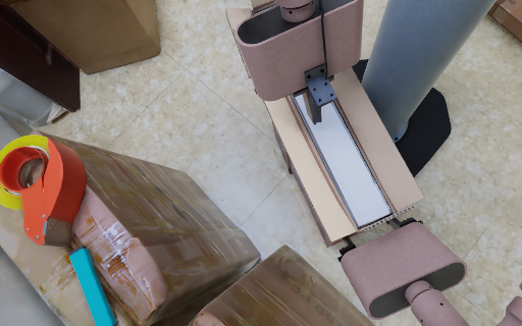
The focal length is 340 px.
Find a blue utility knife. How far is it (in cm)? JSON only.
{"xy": [90, 291], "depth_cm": 53.6}
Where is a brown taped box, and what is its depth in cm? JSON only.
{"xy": [161, 255], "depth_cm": 59.8}
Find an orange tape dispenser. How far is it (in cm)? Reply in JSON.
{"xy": [44, 201], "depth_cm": 53.8}
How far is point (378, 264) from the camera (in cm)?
50.3
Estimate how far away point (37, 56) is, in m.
1.196
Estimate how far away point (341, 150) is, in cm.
56.6
